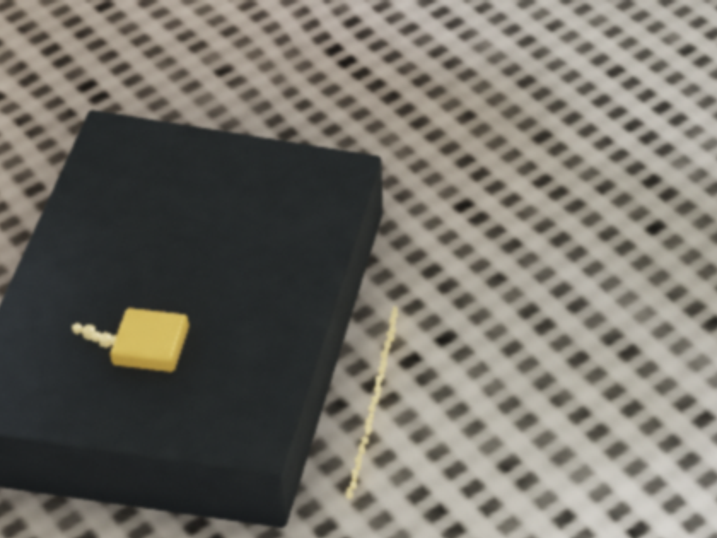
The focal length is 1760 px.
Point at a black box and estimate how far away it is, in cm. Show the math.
Pixel: (181, 397)
Endpoints: (15, 271), (334, 369)
Apparent size = sqrt((334 - 15)**2 + (369 - 271)**2) = 334 px
True size ~ 4.8 cm
Distance = focal length * true size / apparent size = 1760 * 4.8 / 334 = 25.3 cm
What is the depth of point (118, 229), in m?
0.26
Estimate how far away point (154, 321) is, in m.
0.24
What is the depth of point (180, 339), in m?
0.24
